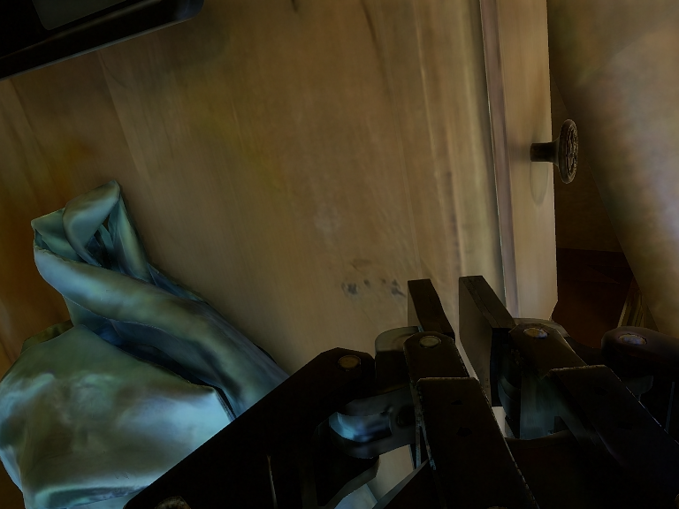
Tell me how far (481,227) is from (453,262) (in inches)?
0.71

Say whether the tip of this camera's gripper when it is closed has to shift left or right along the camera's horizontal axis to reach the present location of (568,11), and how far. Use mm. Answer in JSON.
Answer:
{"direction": "right", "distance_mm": 165}

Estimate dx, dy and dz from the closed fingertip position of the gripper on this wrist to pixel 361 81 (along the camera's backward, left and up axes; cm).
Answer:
(-4.6, 2.3, 8.2)

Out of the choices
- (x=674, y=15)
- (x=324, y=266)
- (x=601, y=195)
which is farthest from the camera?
(x=601, y=195)

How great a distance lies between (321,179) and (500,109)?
8.5 cm

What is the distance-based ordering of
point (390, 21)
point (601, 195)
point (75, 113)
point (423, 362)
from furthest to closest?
1. point (601, 195)
2. point (75, 113)
3. point (390, 21)
4. point (423, 362)

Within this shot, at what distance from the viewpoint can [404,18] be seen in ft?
0.654

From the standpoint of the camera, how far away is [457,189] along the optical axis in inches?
8.80

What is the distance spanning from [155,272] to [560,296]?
720 mm

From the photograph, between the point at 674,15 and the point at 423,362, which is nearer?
the point at 423,362

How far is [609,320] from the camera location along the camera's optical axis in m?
0.812

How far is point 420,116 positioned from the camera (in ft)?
0.698

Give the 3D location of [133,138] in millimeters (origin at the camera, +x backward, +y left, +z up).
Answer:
(-306, 108, 61)

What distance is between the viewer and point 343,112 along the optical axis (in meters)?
0.229

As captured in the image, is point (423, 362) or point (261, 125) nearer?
point (423, 362)

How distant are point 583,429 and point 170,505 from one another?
0.209ft

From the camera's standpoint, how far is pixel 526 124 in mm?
280

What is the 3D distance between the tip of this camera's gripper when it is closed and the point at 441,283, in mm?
71

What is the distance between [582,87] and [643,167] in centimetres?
9.0

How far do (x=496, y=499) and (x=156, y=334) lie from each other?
0.267 metres

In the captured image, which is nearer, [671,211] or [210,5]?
[210,5]

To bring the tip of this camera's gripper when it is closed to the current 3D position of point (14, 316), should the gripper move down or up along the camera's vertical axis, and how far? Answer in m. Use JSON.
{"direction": "down", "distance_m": 0.036}

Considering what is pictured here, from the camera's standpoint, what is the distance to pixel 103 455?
27.4 centimetres

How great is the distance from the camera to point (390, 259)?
0.250 meters

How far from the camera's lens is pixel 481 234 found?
23.5 cm

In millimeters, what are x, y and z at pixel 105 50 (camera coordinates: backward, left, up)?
(-287, 115, 100)

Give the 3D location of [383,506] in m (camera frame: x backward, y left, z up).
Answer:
(-0.087, -0.007, -0.038)
